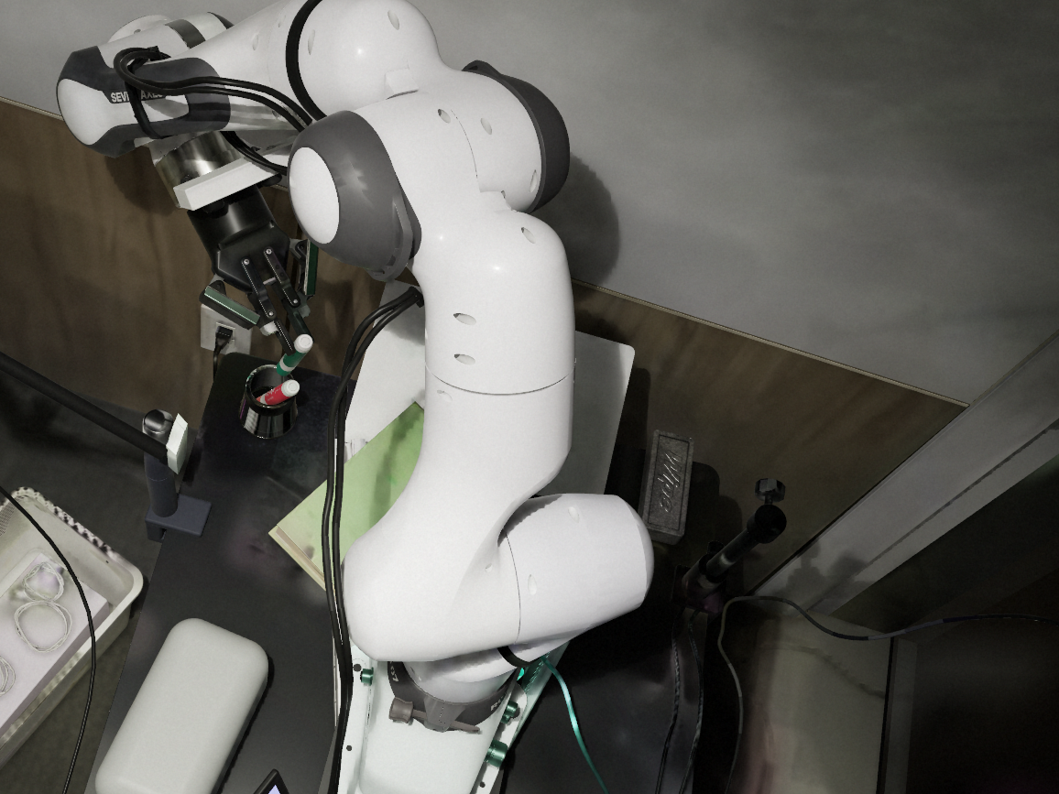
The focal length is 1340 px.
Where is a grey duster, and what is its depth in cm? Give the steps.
Position in the image: (660, 465)
Edges: (658, 541), (671, 432)
Span in pixels = sqrt((671 - 658)^2 + (541 - 432)^2) = 110 px
Physical span ≈ 13.0 cm
Distance = focal length * physical span / span in pixels = 1340 * 13.0 / 110 = 158.4 cm
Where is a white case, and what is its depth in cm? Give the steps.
Position in the image: (191, 699)
Edges: (131, 705), (235, 753)
Span in pixels = sqrt((235 - 131)^2 + (753 - 705)^2) = 115 px
Physical span ≈ 10.9 cm
Distance = focal length * physical span / span in pixels = 1340 * 10.9 / 115 = 127.0 cm
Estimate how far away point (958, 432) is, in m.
1.85
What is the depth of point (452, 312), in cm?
92.2
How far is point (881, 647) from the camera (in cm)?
255.2
